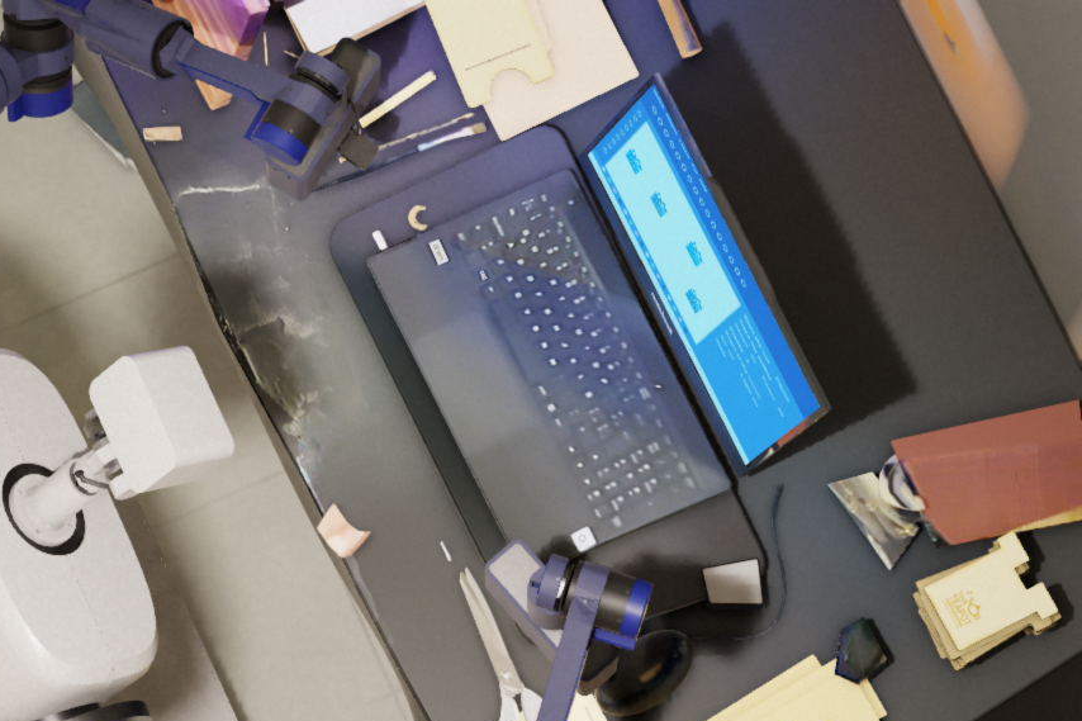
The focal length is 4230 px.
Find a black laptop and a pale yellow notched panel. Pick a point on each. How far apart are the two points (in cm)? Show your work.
Black laptop: at (610, 468), depth ≈ 425.4 cm
Pale yellow notched panel: at (459, 20), depth ≈ 437.6 cm
Difference in the image plane ≈ 48.4 cm
Depth difference = 437.6 - 425.4 = 12.2 cm
Distance = sqrt(difference in the image plane^2 + depth difference^2) = sqrt(48.4^2 + 12.2^2) = 49.9 cm
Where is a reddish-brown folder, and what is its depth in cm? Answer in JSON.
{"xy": [962, 485], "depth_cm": 424.8}
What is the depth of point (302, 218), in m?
4.36
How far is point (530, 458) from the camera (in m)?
4.26
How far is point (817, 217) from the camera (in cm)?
434.6
